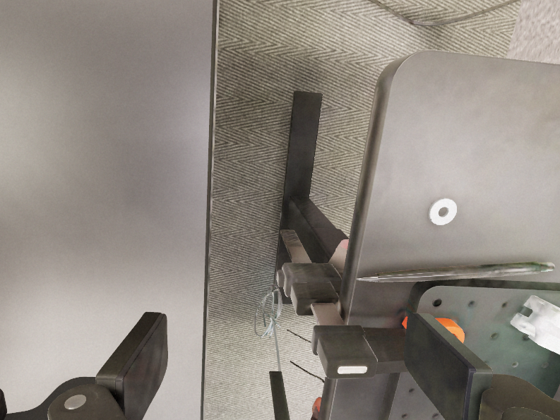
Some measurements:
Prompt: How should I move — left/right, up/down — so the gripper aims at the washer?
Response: You'd go 0.104 m right and 0.026 m up.

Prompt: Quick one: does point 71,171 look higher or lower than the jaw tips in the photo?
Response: In the photo, point 71,171 appears higher than the jaw tips.

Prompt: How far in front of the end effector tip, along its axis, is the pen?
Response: It's 0.094 m.

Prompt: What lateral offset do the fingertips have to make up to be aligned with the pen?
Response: Something like 0.130 m right.

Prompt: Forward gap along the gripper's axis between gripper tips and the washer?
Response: Estimated 0.093 m.

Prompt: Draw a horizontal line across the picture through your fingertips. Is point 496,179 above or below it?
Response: In the picture, point 496,179 is above the fingertips.

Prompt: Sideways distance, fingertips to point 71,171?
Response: Approximately 0.132 m left.

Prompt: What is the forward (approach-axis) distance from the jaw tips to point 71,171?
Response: Roughly 0.095 m.

